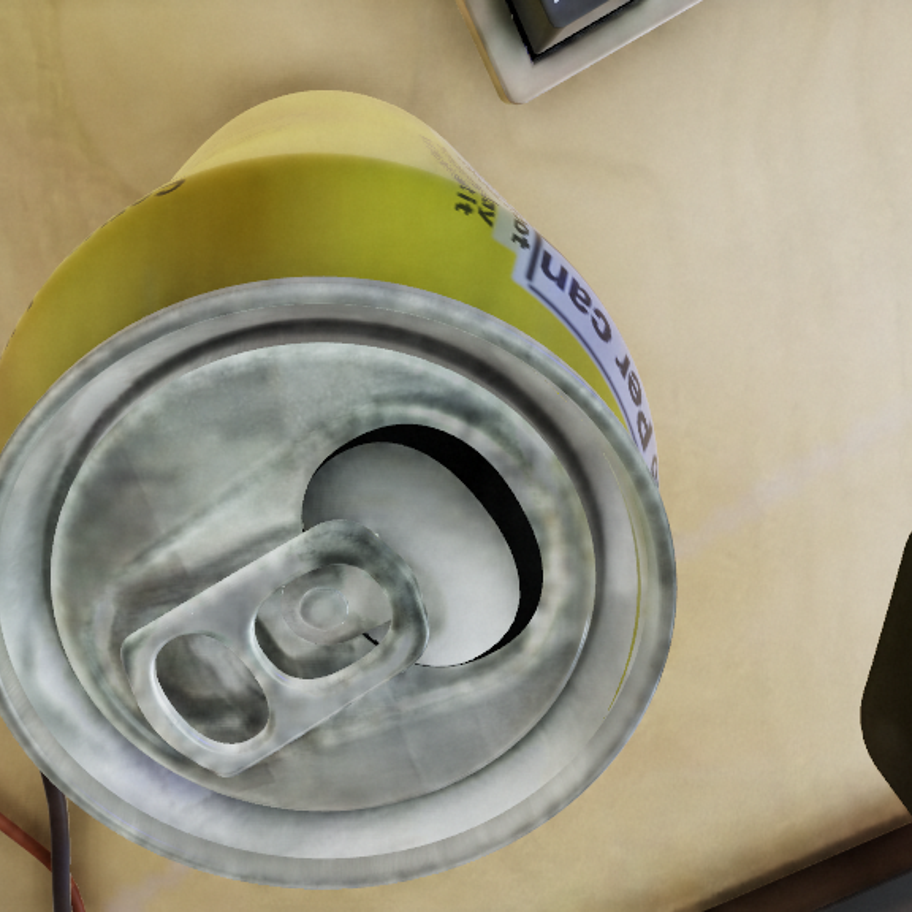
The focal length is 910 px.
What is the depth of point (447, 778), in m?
0.080
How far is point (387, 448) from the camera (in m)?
0.084
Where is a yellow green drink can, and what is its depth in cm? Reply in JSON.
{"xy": [317, 450], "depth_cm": 6.8}
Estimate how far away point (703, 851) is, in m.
0.248
